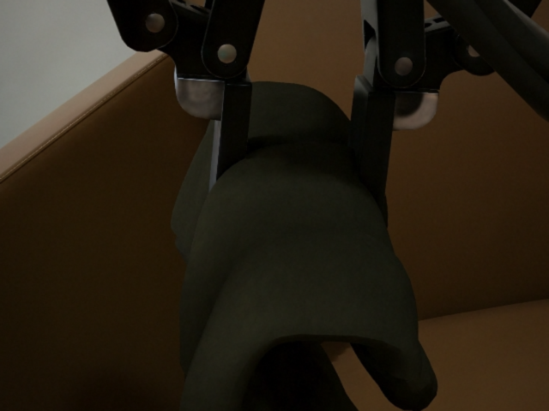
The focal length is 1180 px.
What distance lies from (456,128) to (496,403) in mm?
212

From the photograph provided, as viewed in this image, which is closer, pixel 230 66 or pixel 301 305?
pixel 301 305

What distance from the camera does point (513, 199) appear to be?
84.2 cm

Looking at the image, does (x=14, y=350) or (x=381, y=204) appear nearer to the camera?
(x=381, y=204)

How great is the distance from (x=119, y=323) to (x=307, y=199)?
1.939 feet

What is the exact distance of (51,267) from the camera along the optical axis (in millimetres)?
822

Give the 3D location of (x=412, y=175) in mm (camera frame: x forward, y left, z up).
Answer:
(885, -103, 23)

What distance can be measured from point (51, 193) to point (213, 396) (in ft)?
1.965

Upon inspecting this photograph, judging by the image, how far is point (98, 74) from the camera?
1.330 metres

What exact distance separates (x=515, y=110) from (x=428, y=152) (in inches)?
3.07

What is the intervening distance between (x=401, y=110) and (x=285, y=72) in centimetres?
63.3

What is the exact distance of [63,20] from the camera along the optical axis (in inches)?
51.71

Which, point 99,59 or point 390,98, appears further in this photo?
point 99,59

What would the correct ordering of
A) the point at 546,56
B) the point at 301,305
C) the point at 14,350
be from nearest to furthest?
the point at 546,56 → the point at 301,305 → the point at 14,350

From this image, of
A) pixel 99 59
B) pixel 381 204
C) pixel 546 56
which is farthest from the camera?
pixel 99 59

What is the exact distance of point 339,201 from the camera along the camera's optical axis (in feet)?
0.952

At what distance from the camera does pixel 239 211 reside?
29.0cm

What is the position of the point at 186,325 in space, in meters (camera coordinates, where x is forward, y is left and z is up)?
(0.288, 0.021, -0.029)

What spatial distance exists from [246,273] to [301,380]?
0.094 m

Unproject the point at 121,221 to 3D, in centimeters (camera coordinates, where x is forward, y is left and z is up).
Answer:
(88.4, 11.4, -1.2)

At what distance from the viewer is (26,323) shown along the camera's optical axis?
79.5 cm

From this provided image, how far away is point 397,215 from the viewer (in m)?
0.905

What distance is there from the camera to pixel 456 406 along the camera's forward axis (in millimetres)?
758
